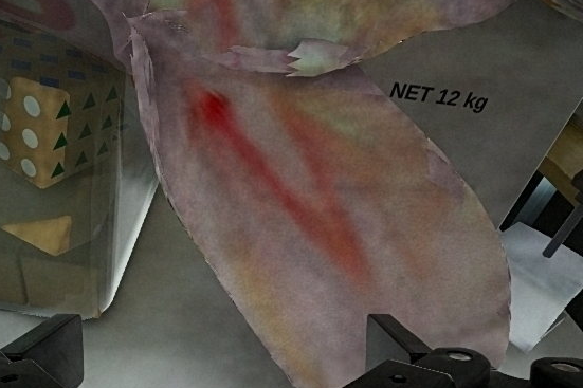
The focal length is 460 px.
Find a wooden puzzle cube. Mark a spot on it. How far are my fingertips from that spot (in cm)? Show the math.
Where the fingertips would meet: at (226, 333), depth ≈ 15.6 cm
Wooden puzzle cube: at (43, 124), depth ≈ 22.1 cm
Ahead = object depth − fingertip depth = 22.1 − 15.6 = 6.5 cm
Right of the fingertips ≈ -8.9 cm
Down from the fingertips ≈ -8.7 cm
Straight-line distance = √(ahead² + right² + down²) = √(6.5² + (-8.9)² + (-8.7)²) = 14.0 cm
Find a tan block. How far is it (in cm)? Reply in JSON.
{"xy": [49, 239], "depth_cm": 27.9}
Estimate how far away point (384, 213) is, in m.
0.230
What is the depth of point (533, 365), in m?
0.092
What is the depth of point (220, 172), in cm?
22.4
